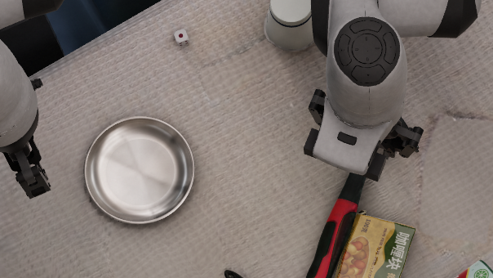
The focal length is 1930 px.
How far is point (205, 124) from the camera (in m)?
2.426
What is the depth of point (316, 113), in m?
2.259
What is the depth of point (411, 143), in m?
2.234
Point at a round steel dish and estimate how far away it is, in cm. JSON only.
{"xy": [130, 178], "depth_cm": 241.3}
